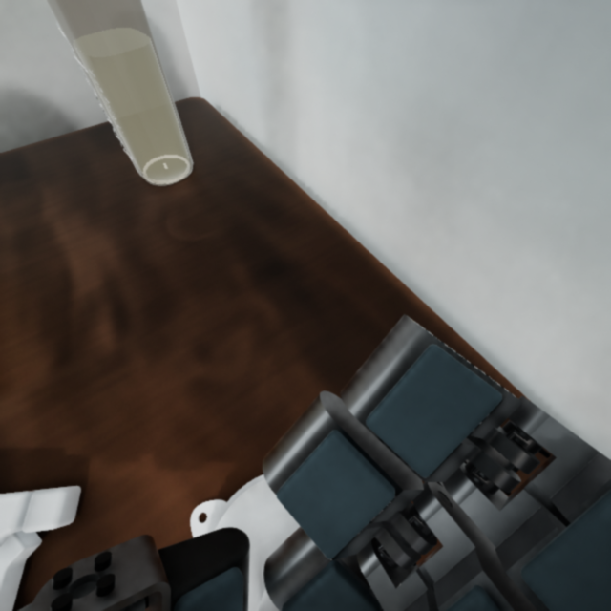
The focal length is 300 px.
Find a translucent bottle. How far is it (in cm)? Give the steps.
Position in the image: (143, 124)
Endpoints: (97, 98), (162, 65)
Apparent size = √((162 - 97)² + (98 - 65)²) = 73 px
True size ≈ 5.5 cm
Distance from the camera = focal length · true size / apparent size = 300 · 5.5 / 73 = 22.6 cm
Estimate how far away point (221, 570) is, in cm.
8.3
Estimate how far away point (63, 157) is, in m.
0.303
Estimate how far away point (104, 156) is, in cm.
30.5
